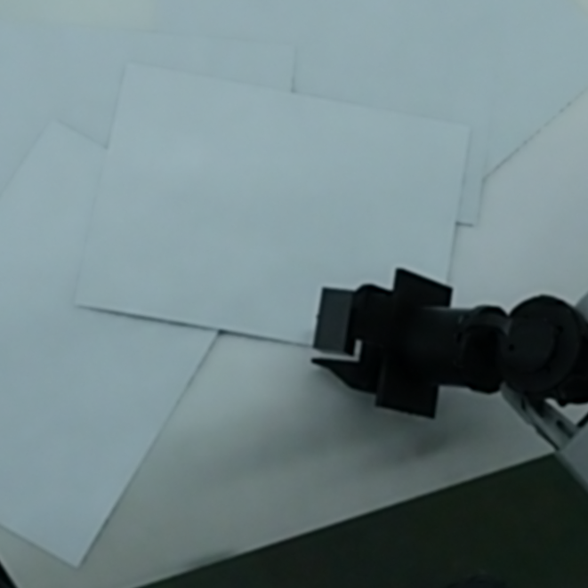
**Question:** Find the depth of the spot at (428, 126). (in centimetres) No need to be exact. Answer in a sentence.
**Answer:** From the lens, the spot at (428, 126) is about 87 cm away.

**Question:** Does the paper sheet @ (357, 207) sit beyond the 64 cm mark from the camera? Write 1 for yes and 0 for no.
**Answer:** 1

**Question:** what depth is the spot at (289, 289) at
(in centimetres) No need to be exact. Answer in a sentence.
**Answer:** The camera's distance to the spot at (289, 289) comes out to 85 cm.

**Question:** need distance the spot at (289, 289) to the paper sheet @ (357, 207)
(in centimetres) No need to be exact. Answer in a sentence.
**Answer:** Going straight from the spot at (289, 289) to the paper sheet @ (357, 207) covers 9 cm.

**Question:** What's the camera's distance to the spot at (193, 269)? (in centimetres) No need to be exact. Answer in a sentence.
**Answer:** The spot at (193, 269) has a depth from the camera of 85 cm.

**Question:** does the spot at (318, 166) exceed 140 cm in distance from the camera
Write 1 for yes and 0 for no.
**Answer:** 0

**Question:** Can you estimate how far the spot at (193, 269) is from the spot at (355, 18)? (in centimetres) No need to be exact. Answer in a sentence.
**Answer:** Measured point to point, the spot at (355, 18) and the spot at (193, 269) are 26 cm apart.

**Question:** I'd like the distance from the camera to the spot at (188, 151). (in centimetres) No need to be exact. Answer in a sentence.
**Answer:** The distance from the camera to the spot at (188, 151) is 86 cm.

